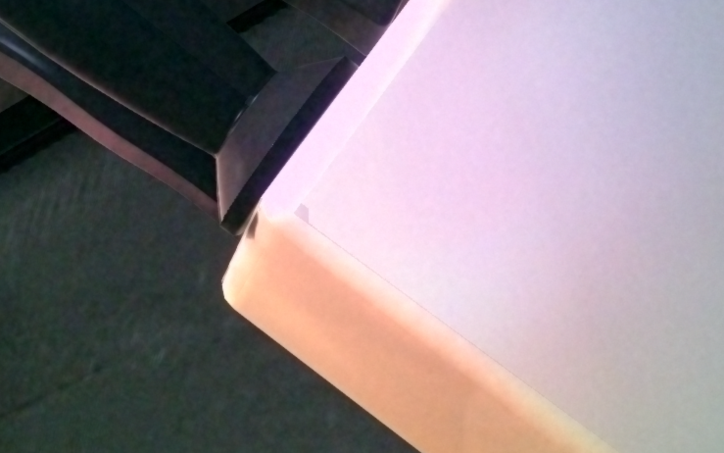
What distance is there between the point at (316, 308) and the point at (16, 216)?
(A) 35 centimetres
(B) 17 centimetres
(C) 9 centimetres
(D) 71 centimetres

A

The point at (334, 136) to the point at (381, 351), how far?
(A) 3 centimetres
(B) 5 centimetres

A

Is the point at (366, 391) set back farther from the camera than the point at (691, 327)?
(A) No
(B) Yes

B

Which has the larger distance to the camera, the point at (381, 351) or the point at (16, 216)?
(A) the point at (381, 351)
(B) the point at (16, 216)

B

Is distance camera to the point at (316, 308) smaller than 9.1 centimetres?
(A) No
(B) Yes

A

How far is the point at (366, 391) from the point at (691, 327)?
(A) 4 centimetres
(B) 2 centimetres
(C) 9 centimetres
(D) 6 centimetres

D

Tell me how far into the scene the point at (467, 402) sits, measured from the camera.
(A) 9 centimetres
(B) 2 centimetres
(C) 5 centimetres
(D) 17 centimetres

D

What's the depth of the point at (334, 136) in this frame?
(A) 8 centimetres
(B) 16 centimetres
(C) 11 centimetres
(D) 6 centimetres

B

